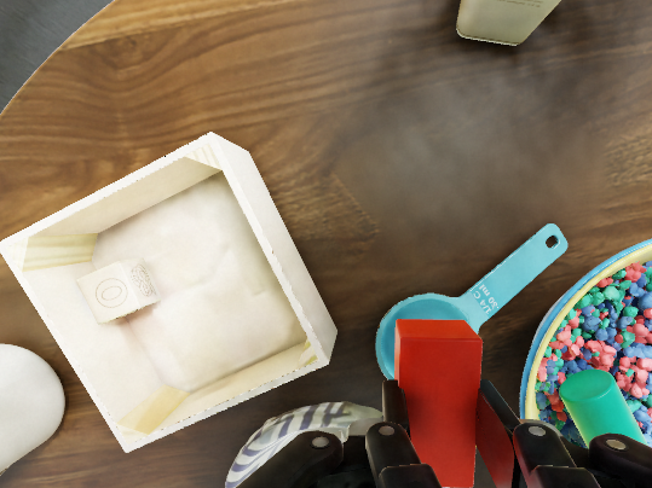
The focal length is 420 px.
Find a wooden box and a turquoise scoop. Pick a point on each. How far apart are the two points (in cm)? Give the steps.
Wooden box: pixel (228, 274), depth ≈ 27.6 cm
Turquoise scoop: pixel (535, 260), depth ≈ 26.2 cm
Gap across the image ≈ 19.7 cm
Depth gap = 27.6 − 26.2 = 1.4 cm
Total distance = √(gap across the image² + depth gap²) = √(19.7² + 1.4²) = 19.7 cm
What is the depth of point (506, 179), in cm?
26.4
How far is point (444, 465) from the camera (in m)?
0.157
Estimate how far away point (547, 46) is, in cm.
24.9
